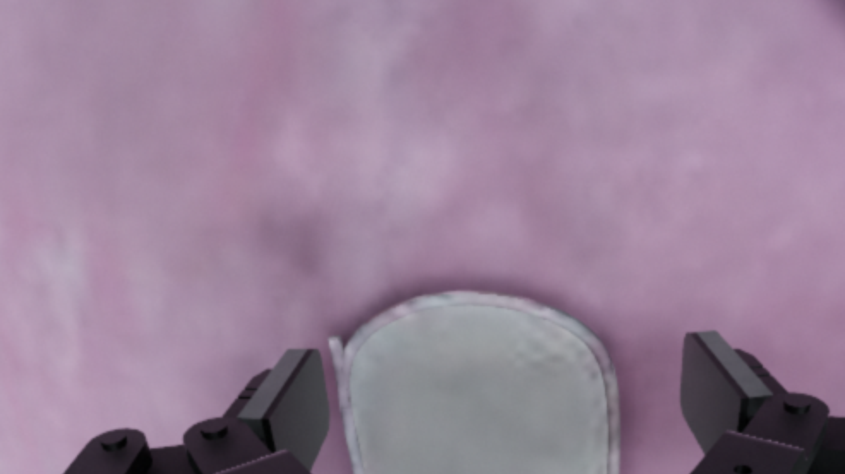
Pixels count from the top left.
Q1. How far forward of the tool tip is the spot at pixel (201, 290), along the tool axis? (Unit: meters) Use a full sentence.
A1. Moving straight along its axis, the tool tip reaches the level of the spot at pixel (201, 290) after 0.030 meters.

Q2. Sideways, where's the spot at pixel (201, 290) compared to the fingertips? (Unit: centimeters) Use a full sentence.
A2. Laterally, the spot at pixel (201, 290) lies away from the gripper tips by 9.0 centimeters left.

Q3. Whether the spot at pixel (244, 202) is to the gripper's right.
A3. no

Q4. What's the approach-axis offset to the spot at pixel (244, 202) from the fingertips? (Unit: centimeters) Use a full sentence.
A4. Moving straight along its axis, the tool tip reaches the level of the spot at pixel (244, 202) after 2.9 centimeters.

